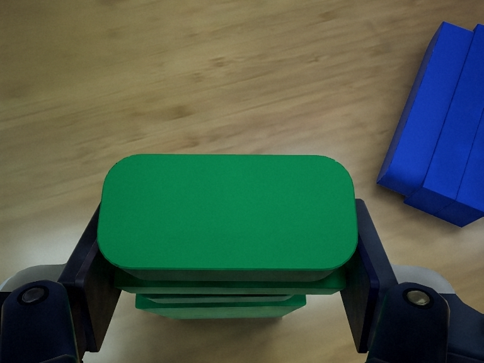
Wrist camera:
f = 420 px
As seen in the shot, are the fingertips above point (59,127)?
no
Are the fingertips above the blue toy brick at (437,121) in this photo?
no
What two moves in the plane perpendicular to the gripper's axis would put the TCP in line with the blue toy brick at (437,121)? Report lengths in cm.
right 12, down 1
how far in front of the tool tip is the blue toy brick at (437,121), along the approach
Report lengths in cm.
13
